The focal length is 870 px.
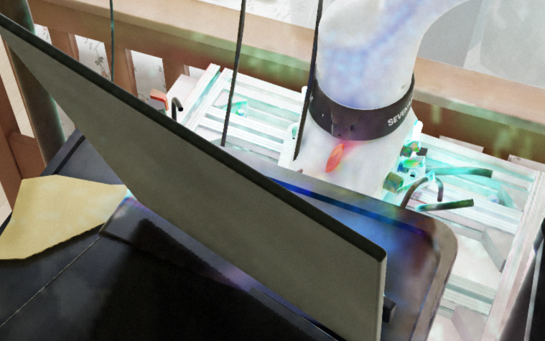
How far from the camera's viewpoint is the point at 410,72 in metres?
0.959

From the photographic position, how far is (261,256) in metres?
0.652

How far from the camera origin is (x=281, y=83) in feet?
4.131

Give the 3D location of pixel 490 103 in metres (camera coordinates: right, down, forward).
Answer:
(0.284, -0.088, 1.134)

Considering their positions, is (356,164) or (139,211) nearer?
(139,211)

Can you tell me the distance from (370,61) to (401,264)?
239 millimetres

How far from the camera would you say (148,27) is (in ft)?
4.109

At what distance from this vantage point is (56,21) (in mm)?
1342

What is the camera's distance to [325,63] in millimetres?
951

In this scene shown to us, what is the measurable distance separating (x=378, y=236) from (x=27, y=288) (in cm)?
31.9

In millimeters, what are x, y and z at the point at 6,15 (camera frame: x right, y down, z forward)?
(-241, -141, 792)

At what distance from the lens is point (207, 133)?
1.154 meters

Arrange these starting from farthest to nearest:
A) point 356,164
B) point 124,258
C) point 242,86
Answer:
point 242,86, point 356,164, point 124,258

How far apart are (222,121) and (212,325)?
1.648ft

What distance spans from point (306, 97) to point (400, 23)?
17.3 cm

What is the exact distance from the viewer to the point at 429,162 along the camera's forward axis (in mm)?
1131

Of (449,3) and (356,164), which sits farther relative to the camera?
(356,164)
